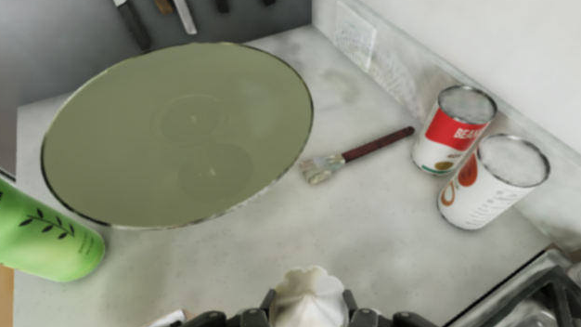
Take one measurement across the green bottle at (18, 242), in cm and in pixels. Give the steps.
Physical span ≈ 7.2 cm
Edges: (11, 267), (33, 197)
Apparent span = √((33 − 11)² + (267 − 197)²) = 73 px
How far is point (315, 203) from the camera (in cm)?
38.2
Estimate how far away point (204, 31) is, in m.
0.545
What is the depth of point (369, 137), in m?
0.451
